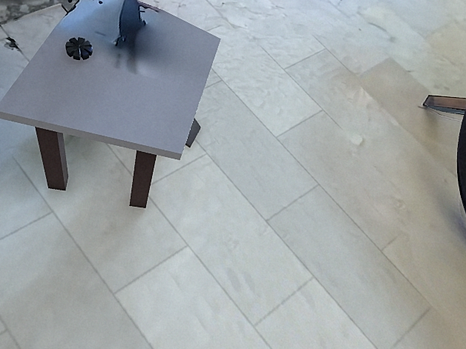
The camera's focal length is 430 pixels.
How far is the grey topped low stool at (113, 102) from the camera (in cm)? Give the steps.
Real size ≈ 22.3 cm
Edge pixels: (29, 60), (186, 139)
Size in the image = √((186 − 29)² + (139 − 60)²) = 176 px
Depth = focal length × real size ÷ size in the image = 430 × 22.3 ÷ 176 = 54.5 cm
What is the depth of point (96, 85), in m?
0.549
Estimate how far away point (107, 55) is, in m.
0.573
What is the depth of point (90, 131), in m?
0.520
